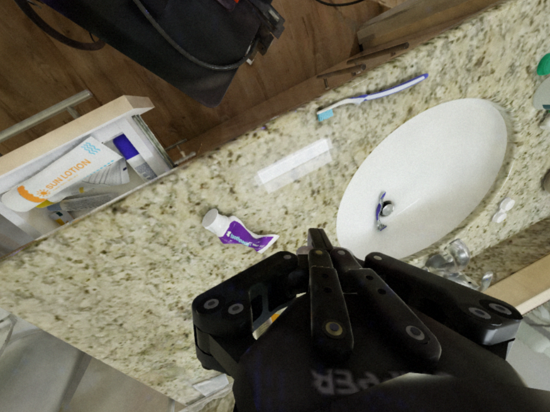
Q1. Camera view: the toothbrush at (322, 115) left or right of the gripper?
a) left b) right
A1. b

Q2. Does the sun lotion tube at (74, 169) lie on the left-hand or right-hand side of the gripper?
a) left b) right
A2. a

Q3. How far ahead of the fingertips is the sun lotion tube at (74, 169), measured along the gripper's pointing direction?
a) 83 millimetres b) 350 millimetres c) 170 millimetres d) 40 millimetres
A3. c

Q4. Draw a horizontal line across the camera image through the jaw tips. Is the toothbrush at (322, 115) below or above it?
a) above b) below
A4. a

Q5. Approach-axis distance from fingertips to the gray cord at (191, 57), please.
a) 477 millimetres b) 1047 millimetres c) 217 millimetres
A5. c

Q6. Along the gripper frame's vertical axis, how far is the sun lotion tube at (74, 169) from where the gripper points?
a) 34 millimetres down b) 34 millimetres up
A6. b

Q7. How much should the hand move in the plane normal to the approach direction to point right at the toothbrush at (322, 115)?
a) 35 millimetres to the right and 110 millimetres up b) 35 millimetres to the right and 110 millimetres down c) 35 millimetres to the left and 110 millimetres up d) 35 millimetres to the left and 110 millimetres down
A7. a

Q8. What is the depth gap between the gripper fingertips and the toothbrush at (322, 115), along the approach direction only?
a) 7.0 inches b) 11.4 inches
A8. a

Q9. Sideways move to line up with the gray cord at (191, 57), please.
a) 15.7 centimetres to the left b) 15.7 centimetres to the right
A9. a

